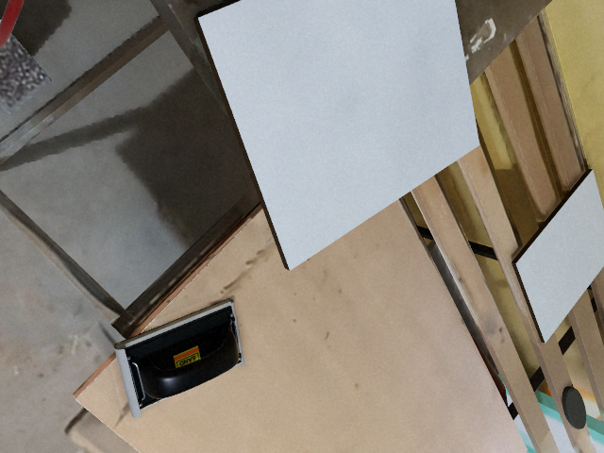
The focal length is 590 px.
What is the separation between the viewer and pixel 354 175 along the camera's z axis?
0.612 metres

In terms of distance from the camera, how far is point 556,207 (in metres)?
1.289

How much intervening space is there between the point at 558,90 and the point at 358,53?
781 mm

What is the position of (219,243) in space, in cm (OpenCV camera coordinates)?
(-11.9, 2.4, 84.9)

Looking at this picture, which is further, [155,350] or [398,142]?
[155,350]

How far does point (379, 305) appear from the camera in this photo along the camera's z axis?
3.398 ft

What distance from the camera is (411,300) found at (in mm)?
1082

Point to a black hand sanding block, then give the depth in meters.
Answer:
(147, 369), 0.752 meters

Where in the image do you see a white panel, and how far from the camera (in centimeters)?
[550,283], 132.2 centimeters

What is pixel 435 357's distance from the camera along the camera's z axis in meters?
1.159

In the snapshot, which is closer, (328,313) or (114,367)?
(114,367)

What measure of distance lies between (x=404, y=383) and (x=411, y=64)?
68.7cm

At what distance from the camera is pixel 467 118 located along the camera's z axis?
2.273 ft

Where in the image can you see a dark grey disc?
(576, 414)

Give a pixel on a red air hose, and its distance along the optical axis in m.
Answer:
(6, 27), 0.505 m

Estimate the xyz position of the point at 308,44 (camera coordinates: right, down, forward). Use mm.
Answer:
(6, -168, 545)

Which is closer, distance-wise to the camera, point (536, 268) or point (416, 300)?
point (416, 300)

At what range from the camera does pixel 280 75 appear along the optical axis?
53.5cm

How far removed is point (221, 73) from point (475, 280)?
83.2cm

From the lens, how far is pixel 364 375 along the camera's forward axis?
1.052 m

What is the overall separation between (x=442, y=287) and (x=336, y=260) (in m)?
0.275
